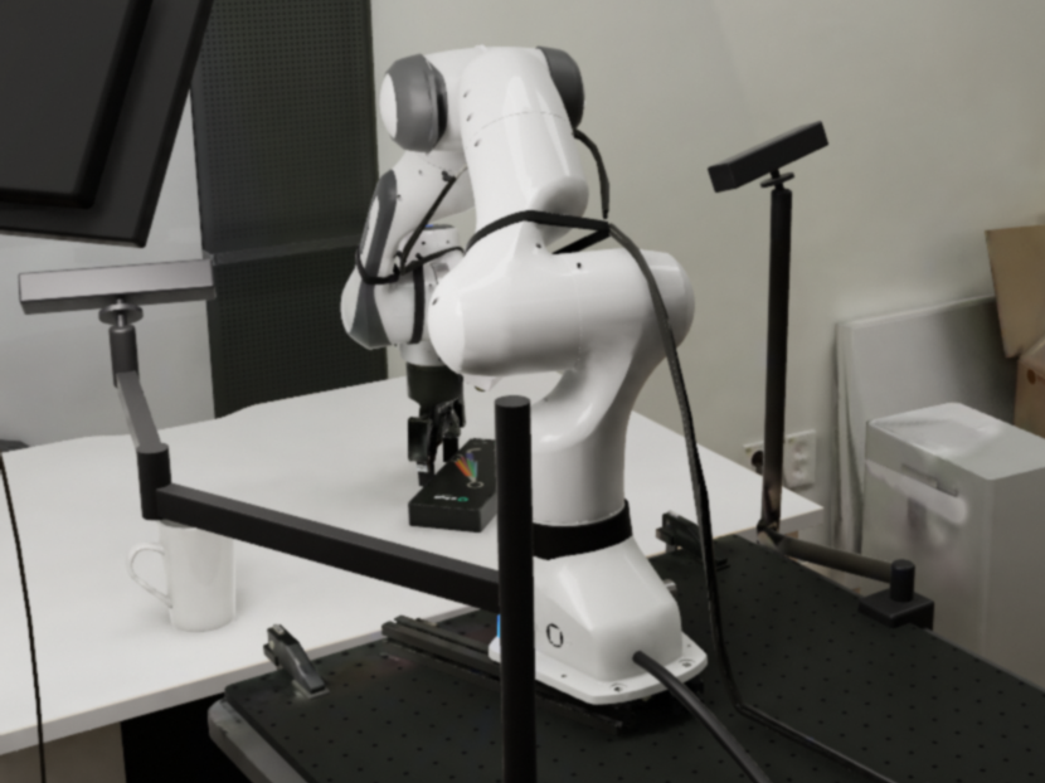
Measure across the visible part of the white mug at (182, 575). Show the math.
True size ≈ 11.3 cm
Edges: (129, 575), (235, 575)
Size in pixels = 235 − 129 = 106 px
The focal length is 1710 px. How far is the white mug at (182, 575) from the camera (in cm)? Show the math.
Depth = focal length × true size ÷ size in pixels = 1710 × 11.3 ÷ 106 = 182.3 cm
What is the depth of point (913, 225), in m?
3.638
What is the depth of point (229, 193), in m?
2.810
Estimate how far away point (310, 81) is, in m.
2.839
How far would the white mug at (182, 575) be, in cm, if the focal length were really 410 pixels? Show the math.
Depth = focal length × true size ÷ size in pixels = 410 × 11.3 ÷ 106 = 43.7 cm
